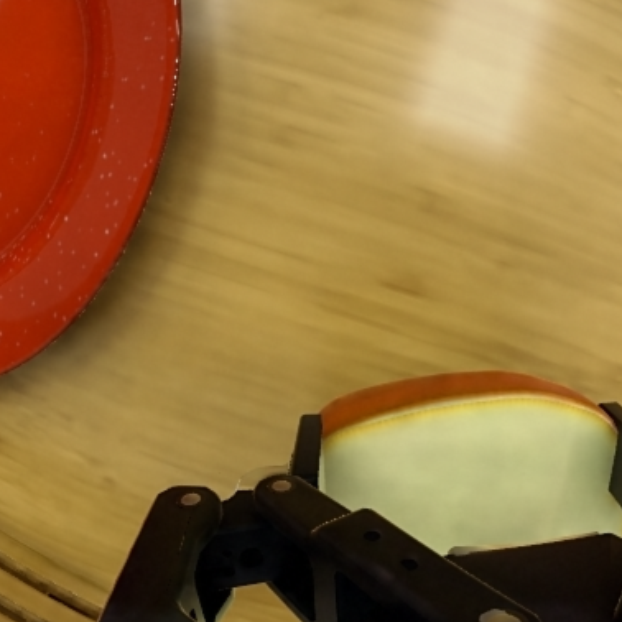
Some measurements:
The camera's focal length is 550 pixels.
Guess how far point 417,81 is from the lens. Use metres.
Along the camera's viewing axis, point 417,81 is 0.187 metres out.
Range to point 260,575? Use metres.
The distance from the camera to point 260,575 is 0.107 metres.
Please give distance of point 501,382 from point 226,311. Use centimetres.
Point 501,382 and point 226,311 are 11.2 centimetres apart.
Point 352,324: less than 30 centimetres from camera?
yes
